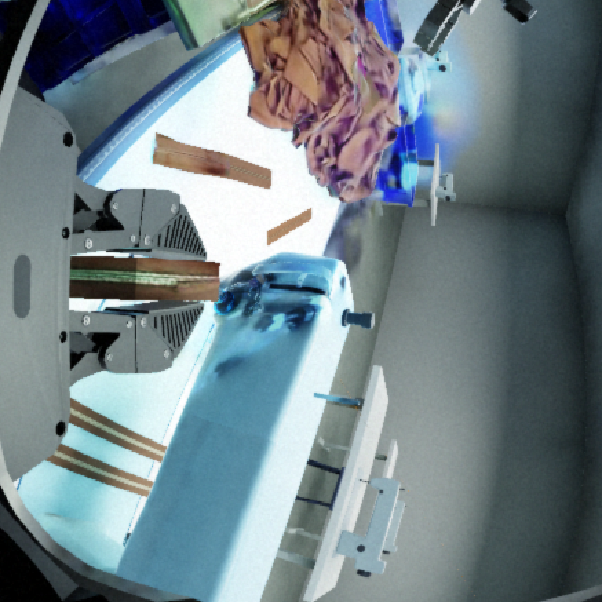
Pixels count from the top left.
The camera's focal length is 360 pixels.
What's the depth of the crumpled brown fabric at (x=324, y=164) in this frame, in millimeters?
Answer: Roughly 759 mm
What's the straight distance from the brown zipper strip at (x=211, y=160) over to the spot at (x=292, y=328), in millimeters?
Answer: Roughly 290 mm
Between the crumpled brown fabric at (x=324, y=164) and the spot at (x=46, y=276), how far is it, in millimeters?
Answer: Roughly 759 mm
